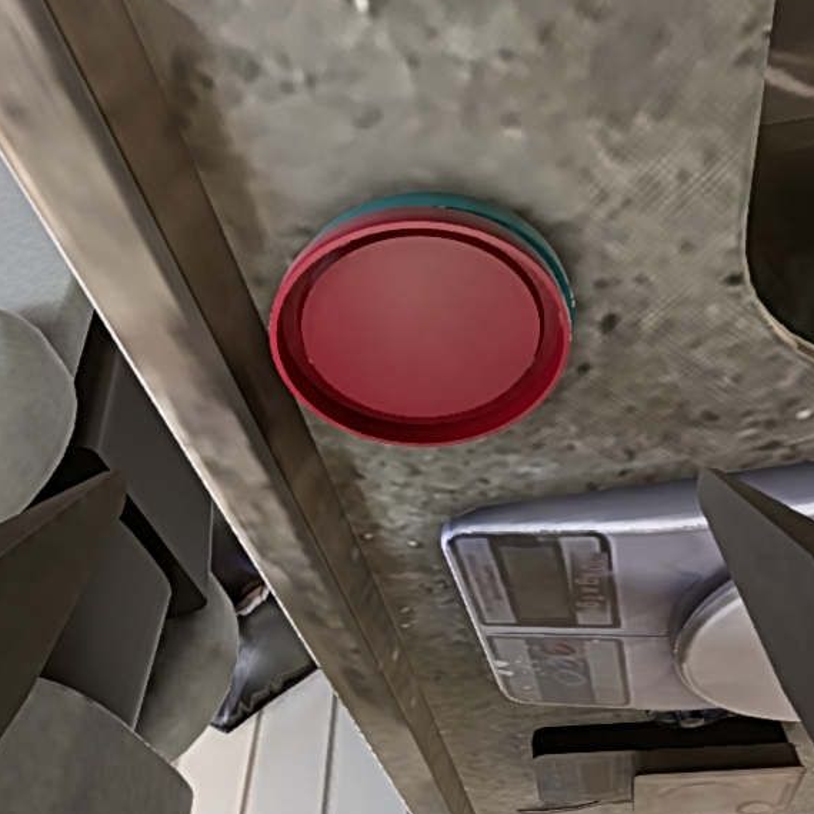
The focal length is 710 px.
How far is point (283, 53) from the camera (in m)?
0.159
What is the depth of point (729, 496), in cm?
10.7
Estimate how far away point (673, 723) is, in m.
0.381
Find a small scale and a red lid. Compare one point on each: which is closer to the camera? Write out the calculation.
Small scale: at (749, 783), depth ~ 38.3 cm
Red lid: at (379, 363), depth ~ 20.4 cm
Comparison: 20.4 < 38.3
Answer: red lid
